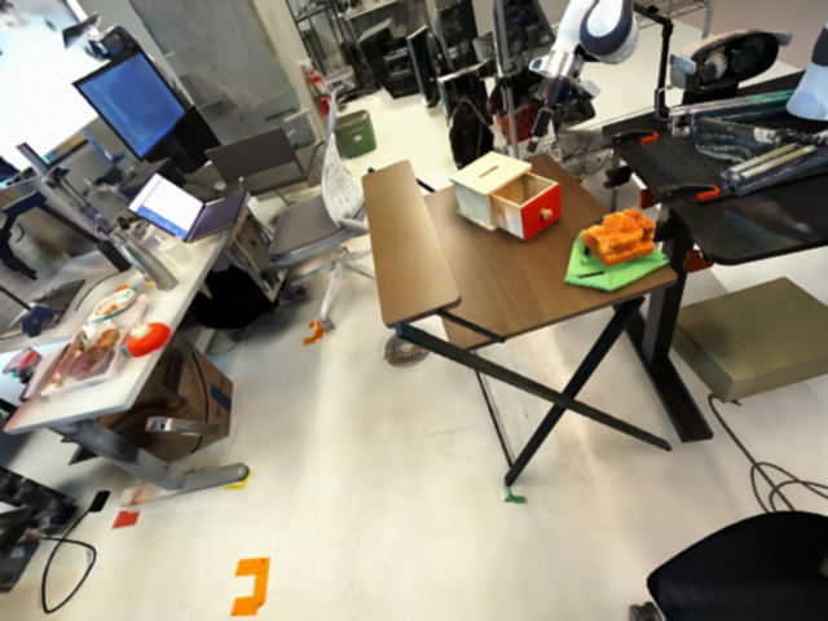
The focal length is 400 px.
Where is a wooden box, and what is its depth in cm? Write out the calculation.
Position in the image: (480, 201)
Endpoints: (448, 177), (561, 213)
Span in pixels = √((561 − 448)² + (213 − 177)²) = 119 px
Physical span ≈ 29.2 cm
Depth = focal length × physical span ÷ span in pixels = 400 × 29.2 ÷ 119 = 98.2 cm
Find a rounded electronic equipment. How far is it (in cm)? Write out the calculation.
Position in the image: (745, 56)
Endpoints: (706, 38), (729, 85)
Span in pixels = √((729 − 706)² + (85 − 38)²) = 52 px
Physical span ≈ 11.5 cm
Depth = focal length × physical span ÷ span in pixels = 400 × 11.5 ÷ 52 = 88.5 cm
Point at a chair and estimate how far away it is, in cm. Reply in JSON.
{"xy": [311, 219], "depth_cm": 184.4}
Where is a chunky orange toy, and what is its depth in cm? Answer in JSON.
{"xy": [606, 245], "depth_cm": 76.6}
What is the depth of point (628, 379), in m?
1.382
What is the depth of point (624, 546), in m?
1.064
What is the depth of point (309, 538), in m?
1.306
